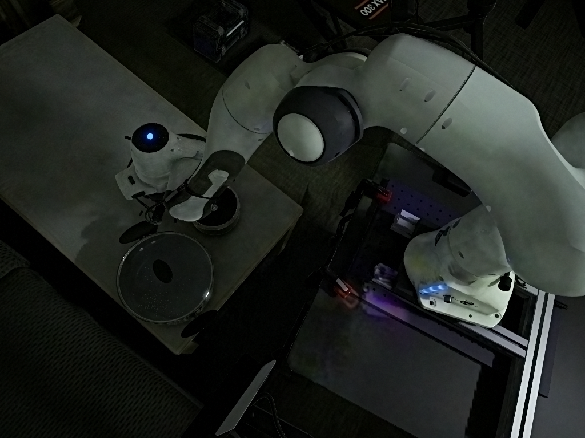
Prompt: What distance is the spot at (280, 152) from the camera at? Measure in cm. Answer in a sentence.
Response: The camera sees the spot at (280, 152) at a depth of 172.4 cm.

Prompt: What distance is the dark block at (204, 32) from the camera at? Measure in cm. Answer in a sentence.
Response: The camera sees the dark block at (204, 32) at a depth of 171.9 cm.

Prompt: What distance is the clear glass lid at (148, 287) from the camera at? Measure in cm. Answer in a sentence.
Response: The camera sees the clear glass lid at (148, 287) at a depth of 85.9 cm.

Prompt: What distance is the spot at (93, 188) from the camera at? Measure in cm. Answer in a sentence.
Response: The camera sees the spot at (93, 188) at a depth of 106.1 cm.

